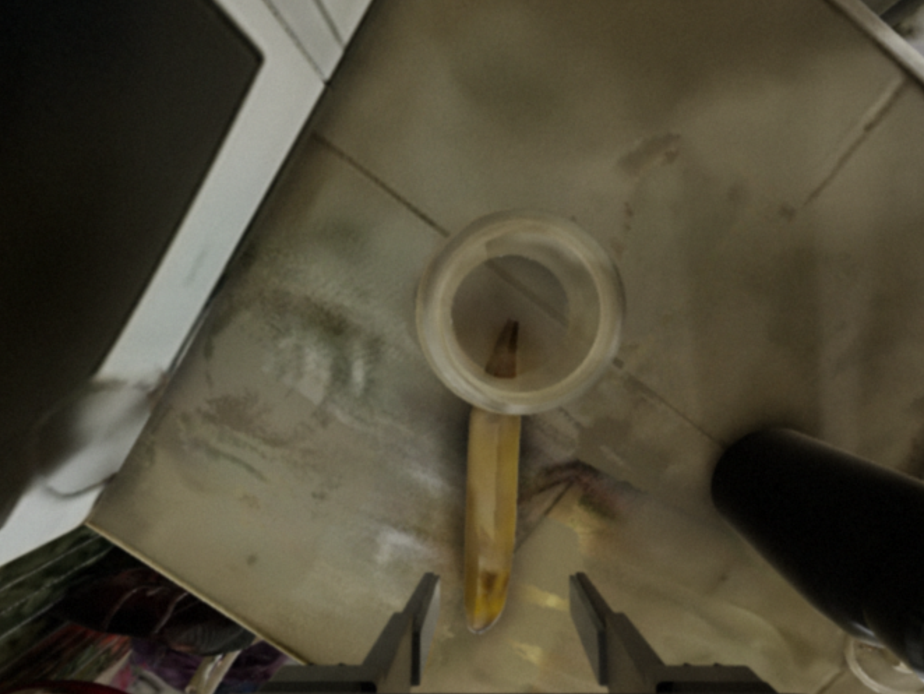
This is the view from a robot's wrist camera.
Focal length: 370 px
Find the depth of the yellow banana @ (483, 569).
242mm
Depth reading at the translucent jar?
235mm
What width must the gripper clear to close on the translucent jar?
73mm
